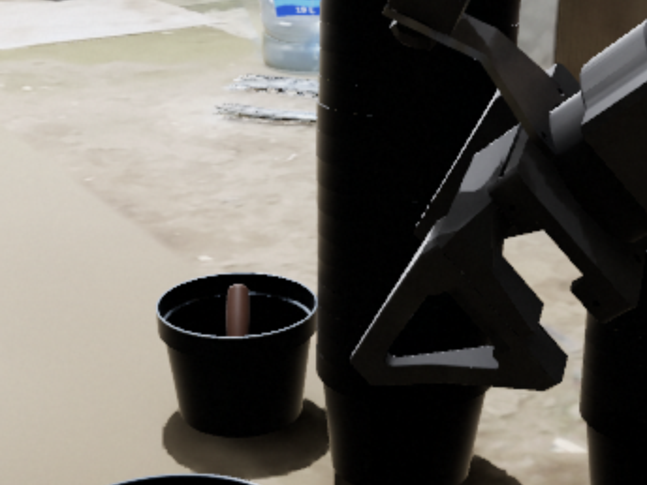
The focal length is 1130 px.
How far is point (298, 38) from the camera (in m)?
2.308
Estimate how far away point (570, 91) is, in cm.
44.3
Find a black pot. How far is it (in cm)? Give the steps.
Position in the image: (264, 369)
Edges: (167, 355), (307, 355)
Size in pixels = 307 − 167 = 140 px
Physical size ≈ 12.2 cm
Depth = focal length × physical size ÷ size in pixels = 1130 × 12.2 ÷ 140 = 98.5 cm
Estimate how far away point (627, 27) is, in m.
1.457
